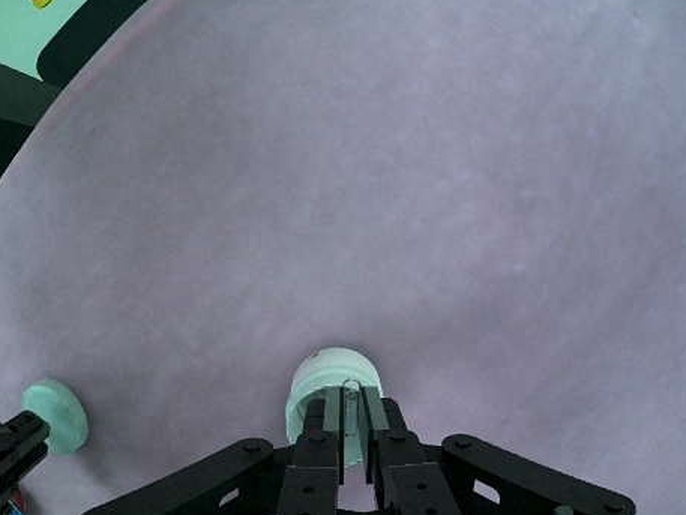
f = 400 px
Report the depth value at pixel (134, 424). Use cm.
22.0
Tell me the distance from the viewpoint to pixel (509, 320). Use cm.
21.6
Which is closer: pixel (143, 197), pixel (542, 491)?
pixel (542, 491)
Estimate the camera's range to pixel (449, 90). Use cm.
20.2
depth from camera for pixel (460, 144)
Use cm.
20.5
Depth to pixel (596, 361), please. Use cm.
22.1
